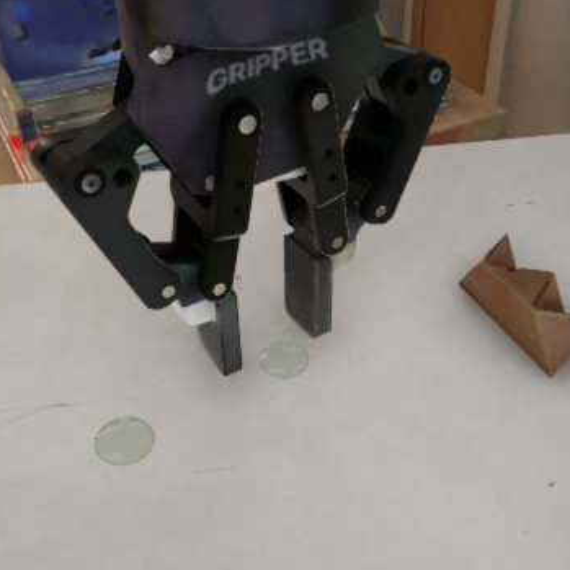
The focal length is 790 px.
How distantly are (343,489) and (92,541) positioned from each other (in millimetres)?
81

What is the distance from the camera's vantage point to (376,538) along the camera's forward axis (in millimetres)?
239

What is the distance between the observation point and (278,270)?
14.00 inches

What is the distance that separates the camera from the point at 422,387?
0.292 meters

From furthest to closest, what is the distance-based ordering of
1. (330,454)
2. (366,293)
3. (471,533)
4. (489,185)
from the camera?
(489,185), (366,293), (330,454), (471,533)

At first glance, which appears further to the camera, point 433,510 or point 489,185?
point 489,185

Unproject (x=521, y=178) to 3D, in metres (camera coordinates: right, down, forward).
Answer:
(0.122, -0.055, 0.415)

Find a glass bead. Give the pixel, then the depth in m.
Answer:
[280,353], 0.296 m

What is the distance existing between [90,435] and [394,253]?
16.2 centimetres

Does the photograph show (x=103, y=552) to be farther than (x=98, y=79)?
No

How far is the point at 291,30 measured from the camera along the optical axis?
19.3cm

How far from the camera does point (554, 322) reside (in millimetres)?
291

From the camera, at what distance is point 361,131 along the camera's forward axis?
0.280 metres

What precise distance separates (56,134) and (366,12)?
0.302 feet

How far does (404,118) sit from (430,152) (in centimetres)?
18.7

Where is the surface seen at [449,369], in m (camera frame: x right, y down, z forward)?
(0.062, 0.032, 0.299)

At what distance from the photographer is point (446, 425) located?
276 mm

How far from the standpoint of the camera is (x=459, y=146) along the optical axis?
1.470 feet
